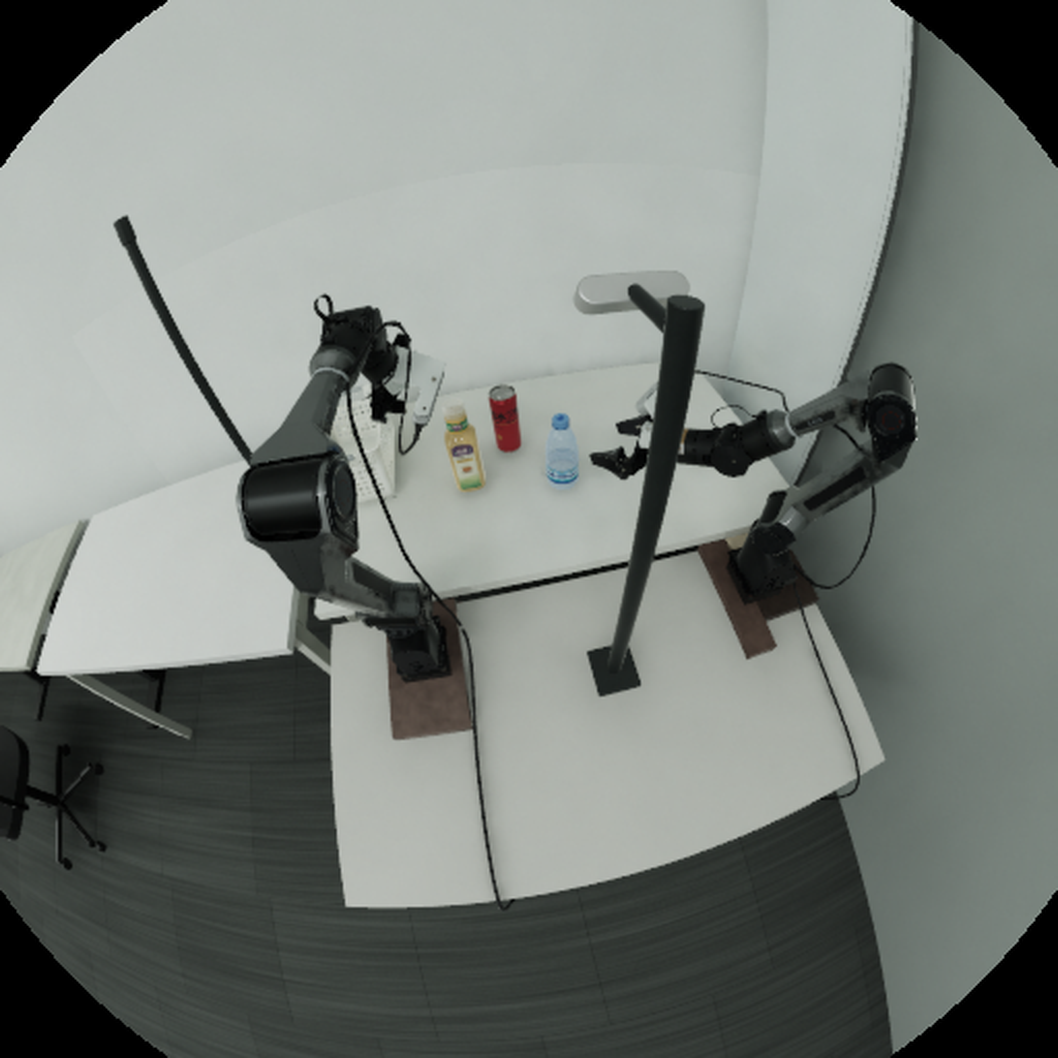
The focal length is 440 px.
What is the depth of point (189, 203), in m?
0.556
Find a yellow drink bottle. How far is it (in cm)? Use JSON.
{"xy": [470, 470], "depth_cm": 84.6}
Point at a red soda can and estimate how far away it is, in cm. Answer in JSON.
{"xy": [505, 437], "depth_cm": 91.5}
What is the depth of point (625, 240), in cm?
86.8
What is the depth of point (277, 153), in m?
0.553
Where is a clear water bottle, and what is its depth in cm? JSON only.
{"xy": [565, 474], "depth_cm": 83.4}
